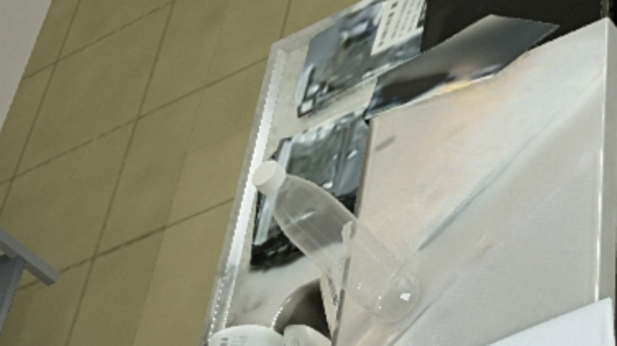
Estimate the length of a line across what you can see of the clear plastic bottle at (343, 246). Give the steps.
Real span ≈ 6.0 cm
Edges: (321, 270), (364, 225)
Span in the image = sqrt((364 - 321)^2 + (270 - 225)^2) = 62 px
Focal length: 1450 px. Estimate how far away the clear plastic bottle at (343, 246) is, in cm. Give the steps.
Depth = focal length * real span / span in the image = 1450 * 6.0 / 62 = 140.3 cm
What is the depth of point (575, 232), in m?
1.397
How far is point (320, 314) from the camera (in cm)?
204.2
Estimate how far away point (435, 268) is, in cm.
148.6
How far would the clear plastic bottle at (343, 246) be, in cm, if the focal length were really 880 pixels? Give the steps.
Depth = focal length * real span / span in the image = 880 * 6.0 / 62 = 85.2 cm
